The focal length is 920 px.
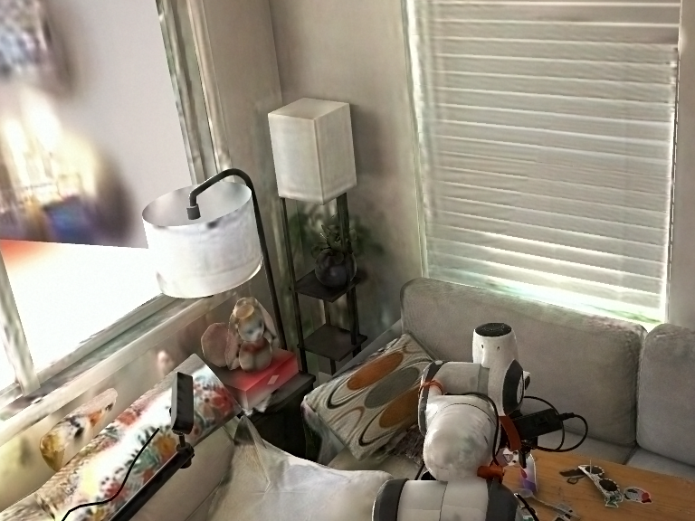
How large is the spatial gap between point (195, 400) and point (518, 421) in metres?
1.37

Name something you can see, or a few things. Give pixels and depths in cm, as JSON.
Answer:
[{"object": "plush toy", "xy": [257, 355], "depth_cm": 320.3}, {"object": "patterned cushion", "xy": [388, 400], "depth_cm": 301.0}, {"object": "shelf lamp", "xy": [312, 172], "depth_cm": 330.3}, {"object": "arc lamp", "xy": [195, 256], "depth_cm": 281.9}]

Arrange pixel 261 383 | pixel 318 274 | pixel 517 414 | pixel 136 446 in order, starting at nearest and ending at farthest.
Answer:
pixel 517 414, pixel 136 446, pixel 261 383, pixel 318 274

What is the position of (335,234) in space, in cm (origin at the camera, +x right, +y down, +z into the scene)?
(-4.8, -10.1, 358.4)

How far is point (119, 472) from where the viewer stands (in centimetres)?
263.0

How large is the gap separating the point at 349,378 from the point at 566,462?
43.20 inches

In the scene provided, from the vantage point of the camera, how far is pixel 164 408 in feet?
9.18

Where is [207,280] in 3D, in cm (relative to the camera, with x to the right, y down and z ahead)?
(-43.6, 6.3, 285.9)

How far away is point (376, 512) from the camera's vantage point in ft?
4.34

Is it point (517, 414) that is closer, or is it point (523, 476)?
point (517, 414)

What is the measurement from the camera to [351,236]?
3.57 meters

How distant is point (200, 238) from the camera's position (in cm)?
279.5

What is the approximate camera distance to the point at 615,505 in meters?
1.93

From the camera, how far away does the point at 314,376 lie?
131.70 inches

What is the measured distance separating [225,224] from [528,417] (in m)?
1.35

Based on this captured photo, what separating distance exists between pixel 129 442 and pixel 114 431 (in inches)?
2.44

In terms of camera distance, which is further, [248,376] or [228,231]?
[248,376]

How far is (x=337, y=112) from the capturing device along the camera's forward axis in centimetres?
329.5
